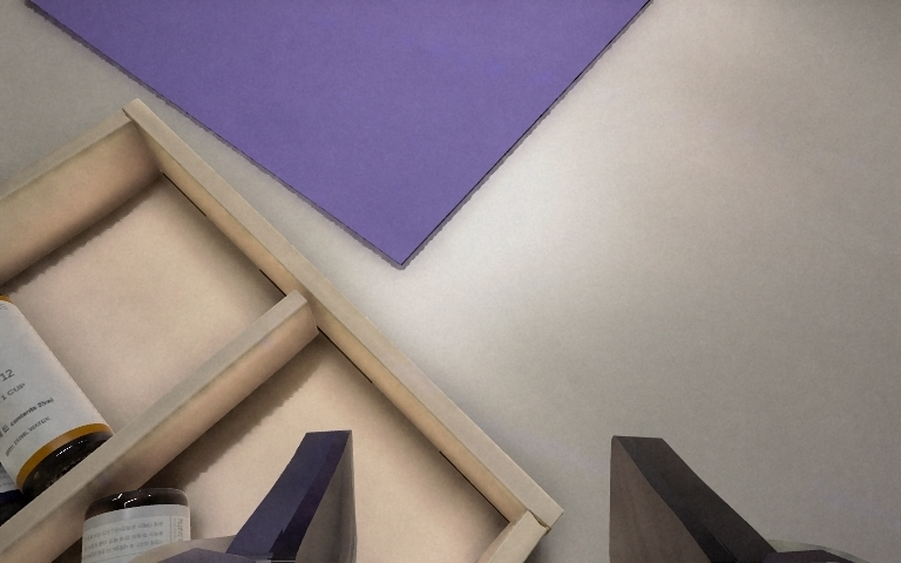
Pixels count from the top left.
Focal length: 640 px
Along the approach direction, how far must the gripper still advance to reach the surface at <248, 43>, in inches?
6.7 in.
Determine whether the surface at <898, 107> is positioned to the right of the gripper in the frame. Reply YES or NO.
YES.
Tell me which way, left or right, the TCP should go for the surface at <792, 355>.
Right.
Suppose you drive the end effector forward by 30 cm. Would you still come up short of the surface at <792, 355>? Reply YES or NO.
NO.
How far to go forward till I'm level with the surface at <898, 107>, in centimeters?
16.6 cm.
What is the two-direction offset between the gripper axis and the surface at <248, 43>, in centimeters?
Left 8.7 cm and up 11.2 cm.
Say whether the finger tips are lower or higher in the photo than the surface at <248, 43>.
Lower.
